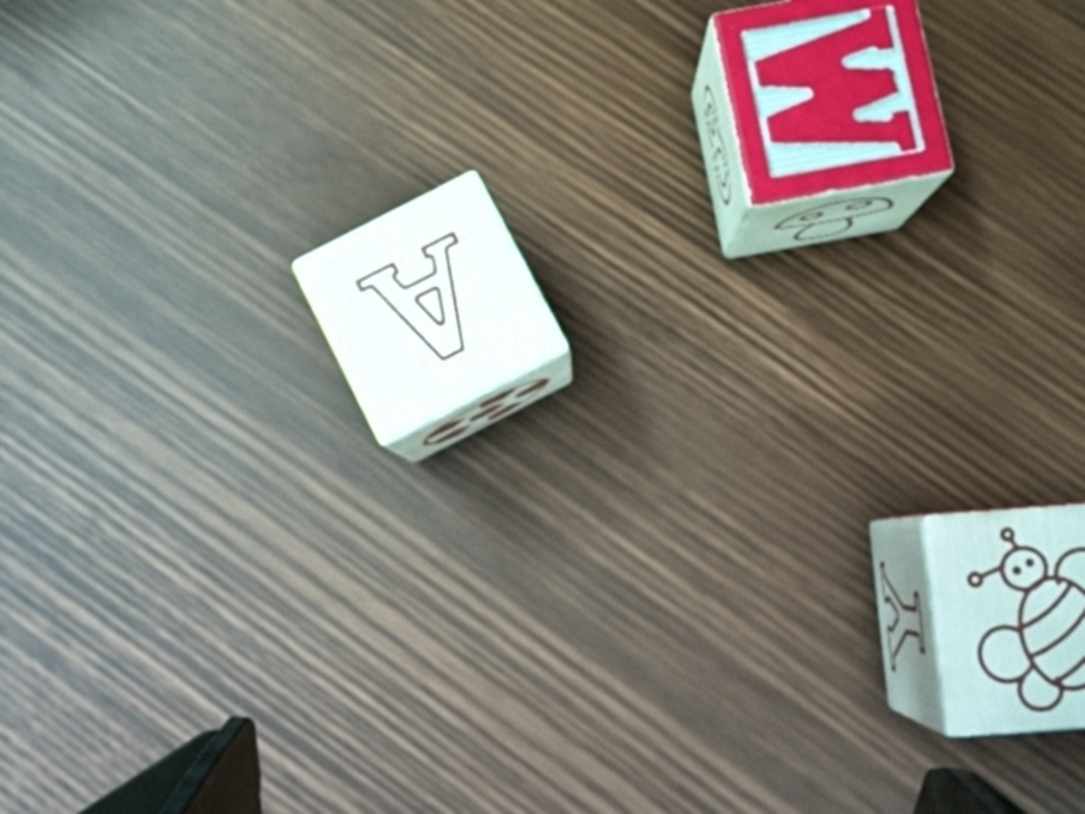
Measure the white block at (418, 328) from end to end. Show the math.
Actual size ≈ 3.0 cm
Opposite edges: (342, 368), (531, 272)
Apparent size = √((531 - 342)² + (368 - 272)²) = 212 px
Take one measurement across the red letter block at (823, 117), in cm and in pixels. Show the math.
Actual size ≈ 3.8 cm
Opposite edges: (700, 142), (938, 94)
Apparent size = √((938 - 700)² + (142 - 94)²) = 243 px
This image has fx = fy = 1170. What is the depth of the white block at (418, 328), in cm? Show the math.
Distance = focal length × actual size / apparent size = 1170 × 3.0 / 212 = 16.6 cm
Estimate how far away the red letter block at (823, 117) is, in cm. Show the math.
Distance = focal length × actual size / apparent size = 1170 × 3.8 / 243 = 18.3 cm
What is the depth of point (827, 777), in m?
0.186
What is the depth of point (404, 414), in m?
0.162
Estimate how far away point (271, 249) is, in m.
0.199
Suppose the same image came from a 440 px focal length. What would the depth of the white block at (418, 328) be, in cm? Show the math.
Distance = focal length × actual size / apparent size = 440 × 3.0 / 212 = 6.2 cm
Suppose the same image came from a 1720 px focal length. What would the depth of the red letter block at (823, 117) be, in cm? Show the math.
Distance = focal length × actual size / apparent size = 1720 × 3.8 / 243 = 26.9 cm
